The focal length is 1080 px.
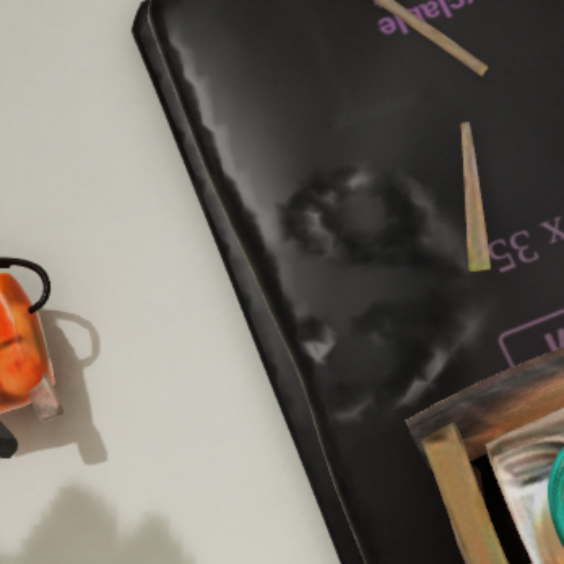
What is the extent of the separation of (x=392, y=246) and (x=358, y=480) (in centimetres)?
7.6

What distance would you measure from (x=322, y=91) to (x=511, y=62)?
63 millimetres

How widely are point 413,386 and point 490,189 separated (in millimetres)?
69

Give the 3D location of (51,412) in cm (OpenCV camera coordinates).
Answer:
(-7.1, 4.0, 33.9)

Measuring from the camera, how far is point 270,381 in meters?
0.352

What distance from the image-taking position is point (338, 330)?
338mm

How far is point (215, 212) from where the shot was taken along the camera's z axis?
369 mm

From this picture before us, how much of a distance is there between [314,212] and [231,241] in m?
0.033

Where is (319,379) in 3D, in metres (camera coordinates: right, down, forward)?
(0.012, 0.030, 0.335)

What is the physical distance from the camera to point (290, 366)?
350mm

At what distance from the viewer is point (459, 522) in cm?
26.6

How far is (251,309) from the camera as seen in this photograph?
35.8cm

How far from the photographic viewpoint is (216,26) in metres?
0.372

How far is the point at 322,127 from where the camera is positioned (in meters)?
0.358

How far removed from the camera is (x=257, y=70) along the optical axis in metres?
0.366

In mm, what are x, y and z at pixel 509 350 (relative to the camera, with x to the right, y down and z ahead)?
(71, 21, 332)
